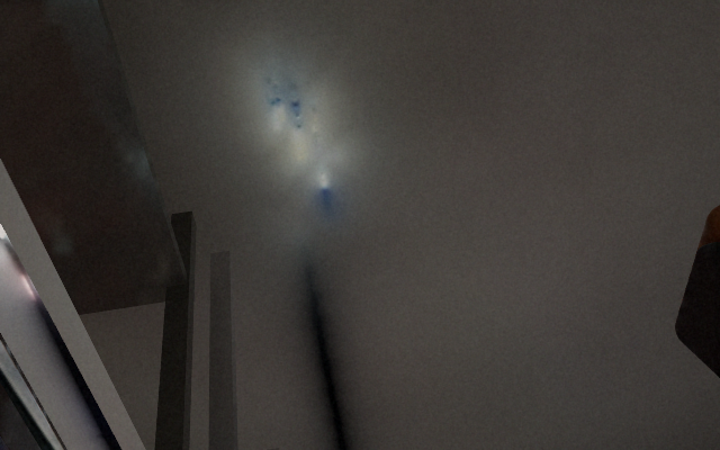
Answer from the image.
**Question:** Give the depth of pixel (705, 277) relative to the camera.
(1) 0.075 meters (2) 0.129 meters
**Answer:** 2

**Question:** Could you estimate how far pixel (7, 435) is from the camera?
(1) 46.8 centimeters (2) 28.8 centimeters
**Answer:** 1

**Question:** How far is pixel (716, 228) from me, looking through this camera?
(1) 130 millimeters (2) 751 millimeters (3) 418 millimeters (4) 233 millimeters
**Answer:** 1

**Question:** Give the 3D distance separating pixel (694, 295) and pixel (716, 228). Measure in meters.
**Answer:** 0.012 meters

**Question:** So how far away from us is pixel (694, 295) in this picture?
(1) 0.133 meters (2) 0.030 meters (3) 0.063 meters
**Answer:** 1

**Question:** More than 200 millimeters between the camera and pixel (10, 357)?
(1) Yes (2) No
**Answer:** 1

